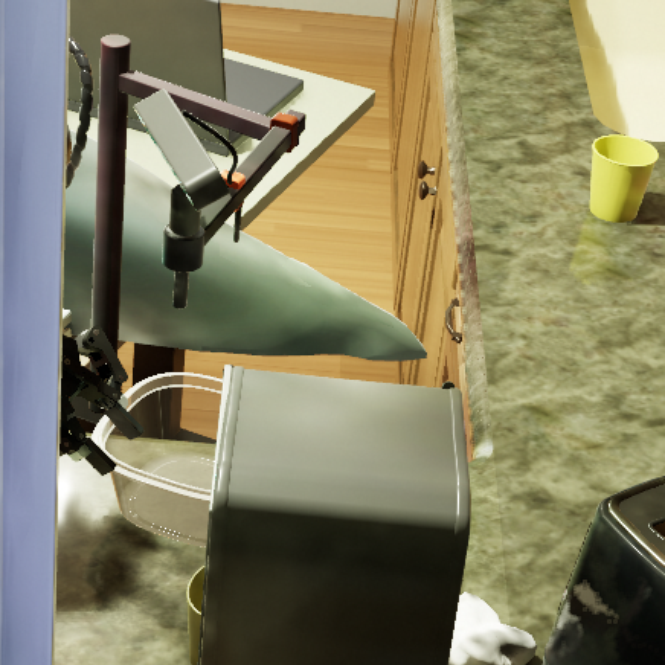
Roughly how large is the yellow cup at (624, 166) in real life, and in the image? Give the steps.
True size ≈ 11.0 cm
Edges: (622, 222), (626, 135)
Size in the image = √((626 − 622)² + (222 − 135)²) = 87 px
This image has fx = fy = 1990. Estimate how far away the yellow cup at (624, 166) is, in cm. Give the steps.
Depth = focal length × true size ÷ size in the image = 1990 × 11.0 ÷ 87 = 251.6 cm
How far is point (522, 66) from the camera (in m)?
2.859
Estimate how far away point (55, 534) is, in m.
1.308
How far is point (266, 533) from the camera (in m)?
1.353
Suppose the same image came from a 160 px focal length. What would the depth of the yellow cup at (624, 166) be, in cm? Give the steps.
Depth = focal length × true size ÷ size in the image = 160 × 11.0 ÷ 87 = 20.2 cm
